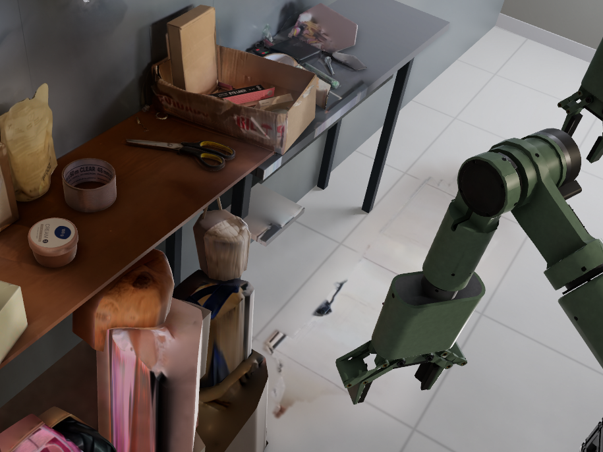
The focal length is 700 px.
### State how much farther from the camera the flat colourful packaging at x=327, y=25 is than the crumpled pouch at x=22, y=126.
2.2 feet.

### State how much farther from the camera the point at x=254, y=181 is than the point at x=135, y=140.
1.0 feet.

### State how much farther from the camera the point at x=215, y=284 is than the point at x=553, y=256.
2.5 feet.

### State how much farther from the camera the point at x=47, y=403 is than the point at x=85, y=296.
0.7 feet.

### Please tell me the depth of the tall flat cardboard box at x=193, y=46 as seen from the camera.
4.5 feet.

